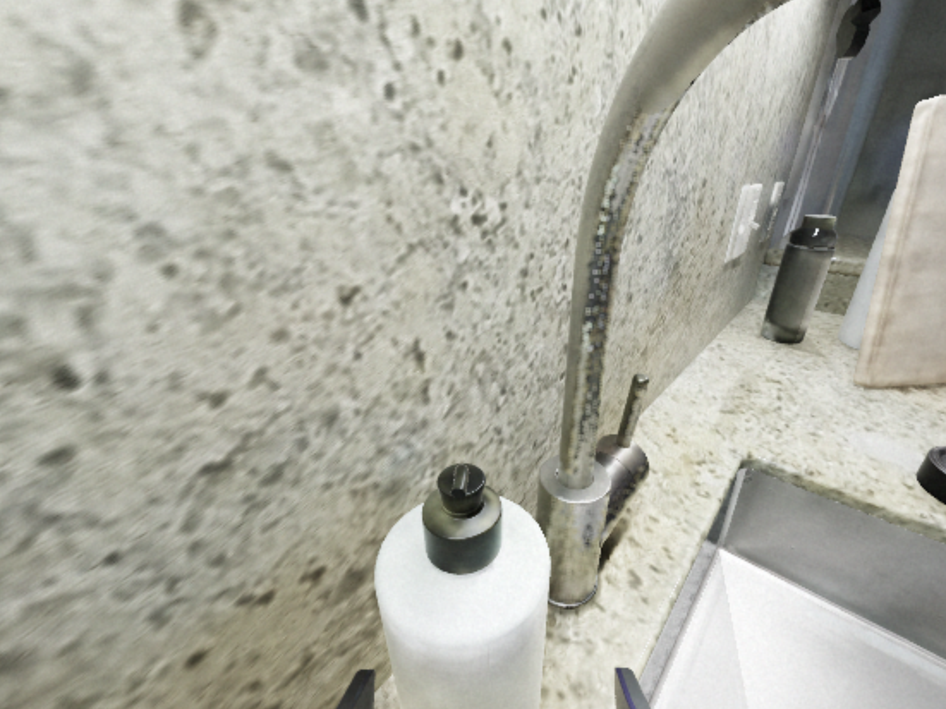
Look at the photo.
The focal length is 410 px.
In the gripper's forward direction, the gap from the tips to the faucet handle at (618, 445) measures 18 centimeters.
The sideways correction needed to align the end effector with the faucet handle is 10 centimeters to the right.
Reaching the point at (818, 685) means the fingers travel 31 centimeters to the right, 16 centimeters down and 26 centimeters forward.
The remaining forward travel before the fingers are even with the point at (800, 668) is 27 centimeters.
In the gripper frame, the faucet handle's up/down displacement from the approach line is 7 centimeters up.
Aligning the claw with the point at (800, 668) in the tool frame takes 30 centimeters to the right and 16 centimeters down.
